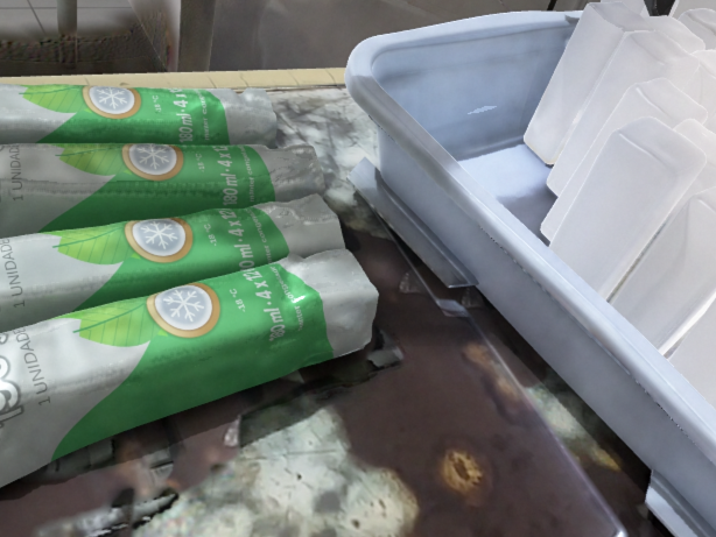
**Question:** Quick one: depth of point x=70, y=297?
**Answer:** ~0.356 m.

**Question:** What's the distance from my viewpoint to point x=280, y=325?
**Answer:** ~0.375 m.

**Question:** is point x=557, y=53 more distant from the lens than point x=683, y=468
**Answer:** Yes.

